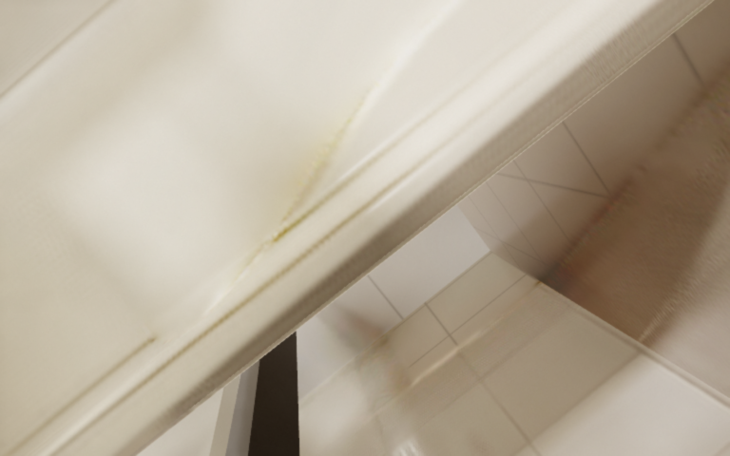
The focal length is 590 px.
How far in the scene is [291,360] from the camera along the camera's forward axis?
60.2 centimetres

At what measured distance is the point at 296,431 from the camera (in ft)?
1.54

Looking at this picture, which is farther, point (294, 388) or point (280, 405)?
point (294, 388)

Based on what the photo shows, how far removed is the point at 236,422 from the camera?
49.5 cm

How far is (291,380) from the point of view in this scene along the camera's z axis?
557mm

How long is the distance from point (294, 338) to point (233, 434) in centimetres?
19.5

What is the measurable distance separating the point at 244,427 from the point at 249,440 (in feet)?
0.13

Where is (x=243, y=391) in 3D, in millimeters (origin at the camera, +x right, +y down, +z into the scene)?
(-111, 151, 540)

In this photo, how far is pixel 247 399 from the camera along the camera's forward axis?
506 mm

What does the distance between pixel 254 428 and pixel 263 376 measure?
0.306ft

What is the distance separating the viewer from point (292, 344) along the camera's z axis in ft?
2.12

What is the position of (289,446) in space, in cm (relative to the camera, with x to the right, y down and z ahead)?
(-5.7, 16.5, 44.3)

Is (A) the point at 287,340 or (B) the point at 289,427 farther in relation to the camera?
(A) the point at 287,340

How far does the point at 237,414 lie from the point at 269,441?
0.09m

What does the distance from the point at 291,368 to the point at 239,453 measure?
16.1cm

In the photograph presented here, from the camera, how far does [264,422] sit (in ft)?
1.49

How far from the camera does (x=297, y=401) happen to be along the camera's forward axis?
20.58 inches

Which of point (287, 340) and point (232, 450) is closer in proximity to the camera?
point (232, 450)

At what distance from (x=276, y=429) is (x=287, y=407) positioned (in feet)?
0.15

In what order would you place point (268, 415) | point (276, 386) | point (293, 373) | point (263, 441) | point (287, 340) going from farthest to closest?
point (287, 340), point (293, 373), point (276, 386), point (268, 415), point (263, 441)

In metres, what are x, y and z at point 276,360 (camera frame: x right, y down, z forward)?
(-0.087, 0.131, 0.579)

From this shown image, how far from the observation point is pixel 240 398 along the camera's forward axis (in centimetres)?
53.9

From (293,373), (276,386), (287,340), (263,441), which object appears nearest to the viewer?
(263,441)
